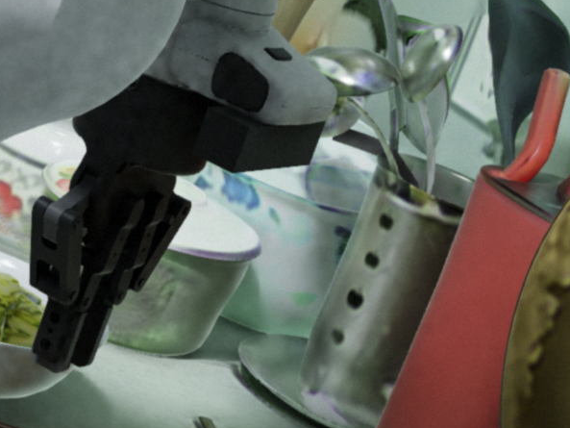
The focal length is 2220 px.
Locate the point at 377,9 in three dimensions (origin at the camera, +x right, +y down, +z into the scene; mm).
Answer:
(77, -170, 1847)

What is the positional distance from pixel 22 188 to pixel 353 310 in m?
0.270

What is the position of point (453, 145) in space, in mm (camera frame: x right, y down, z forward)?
(129, -53, 1710)

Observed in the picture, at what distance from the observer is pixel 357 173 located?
63.79 inches

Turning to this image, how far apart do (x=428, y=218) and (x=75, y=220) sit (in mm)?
418

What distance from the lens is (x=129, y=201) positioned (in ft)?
3.804

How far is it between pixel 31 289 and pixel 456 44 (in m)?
0.318

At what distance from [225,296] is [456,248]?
0.204m

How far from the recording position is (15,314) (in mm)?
1313

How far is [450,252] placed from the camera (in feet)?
4.647

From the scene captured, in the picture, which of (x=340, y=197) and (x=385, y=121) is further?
(x=385, y=121)

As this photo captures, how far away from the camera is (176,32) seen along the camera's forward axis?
1.116m

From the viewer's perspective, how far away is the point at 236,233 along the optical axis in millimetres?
1547

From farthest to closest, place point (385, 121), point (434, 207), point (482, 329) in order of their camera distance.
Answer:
point (385, 121) > point (434, 207) > point (482, 329)

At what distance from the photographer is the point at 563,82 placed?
1411mm

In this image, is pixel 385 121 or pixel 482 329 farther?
pixel 385 121

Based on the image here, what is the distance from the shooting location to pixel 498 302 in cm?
136.7
